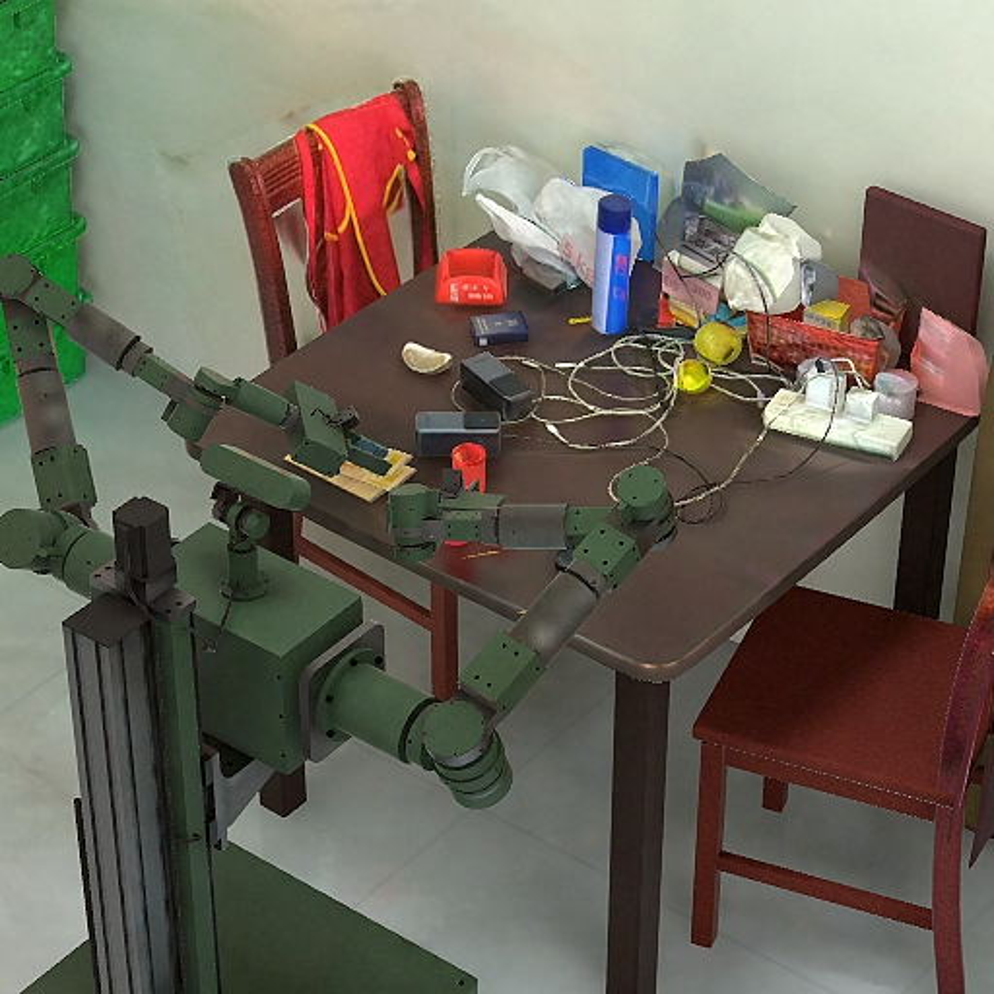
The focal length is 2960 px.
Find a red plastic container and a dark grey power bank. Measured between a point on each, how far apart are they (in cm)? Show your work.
Red plastic container: at (486, 270), depth ~ 490.0 cm
Dark grey power bank: at (501, 381), depth ~ 455.1 cm
Gap across the image ~ 19.8 cm
Depth gap = 490.0 - 455.1 = 34.9 cm
Distance = sqrt(gap across the image**2 + depth gap**2) = sqrt(19.8**2 + 34.9**2) = 40.1 cm
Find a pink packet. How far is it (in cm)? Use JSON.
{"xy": [952, 381], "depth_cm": 455.7}
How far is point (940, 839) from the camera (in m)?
4.382
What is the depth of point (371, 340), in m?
4.739
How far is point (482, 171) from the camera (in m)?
4.927
